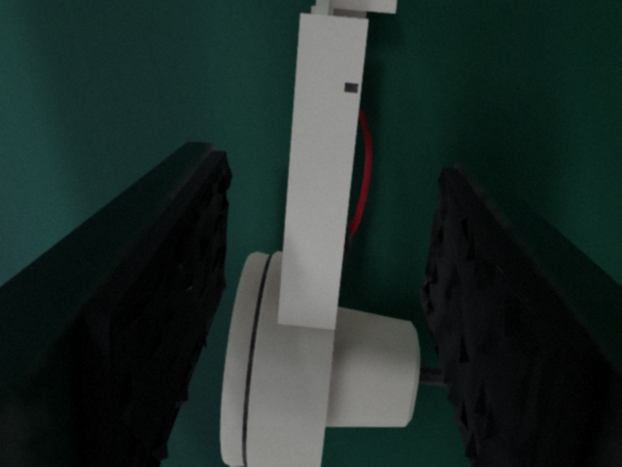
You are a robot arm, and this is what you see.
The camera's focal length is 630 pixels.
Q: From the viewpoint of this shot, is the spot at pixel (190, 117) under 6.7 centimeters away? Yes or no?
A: no
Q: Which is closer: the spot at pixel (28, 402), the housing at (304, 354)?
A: the spot at pixel (28, 402)
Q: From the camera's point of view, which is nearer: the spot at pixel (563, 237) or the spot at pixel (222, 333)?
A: the spot at pixel (563, 237)
